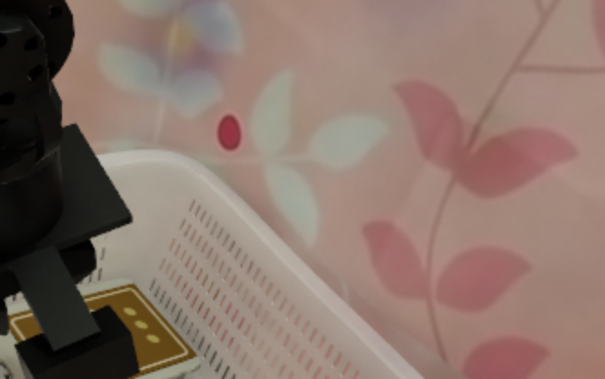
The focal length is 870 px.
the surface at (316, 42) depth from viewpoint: 52.0 centimeters
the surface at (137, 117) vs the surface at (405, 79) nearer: the surface at (405, 79)
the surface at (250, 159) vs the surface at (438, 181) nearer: the surface at (438, 181)
